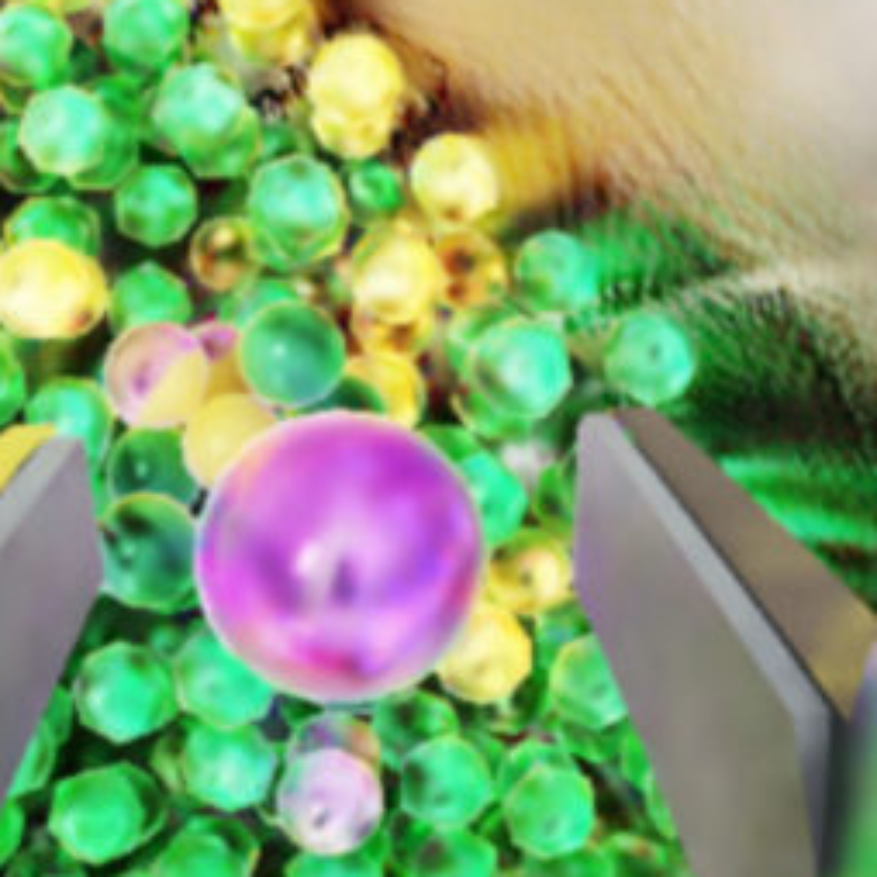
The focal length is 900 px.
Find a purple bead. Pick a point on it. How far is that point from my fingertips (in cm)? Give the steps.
Where the fingertips would meet: at (332, 501), depth ≈ 7.7 cm
Purple bead: at (315, 595), depth ≈ 7.7 cm
Forward = object depth - fingertip depth = 7.7 - 7.7 = 0.0 cm
Right of the fingertips ≈ -0.1 cm
Down from the fingertips ≈ 0.8 cm
Total distance = sqrt(forward^2 + right^2 + down^2) = sqrt(0.0^2 + (-0.1)^2 + 0.8^2) = 0.8 cm
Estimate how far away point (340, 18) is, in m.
0.130
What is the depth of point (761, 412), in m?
0.114
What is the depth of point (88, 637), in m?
0.136
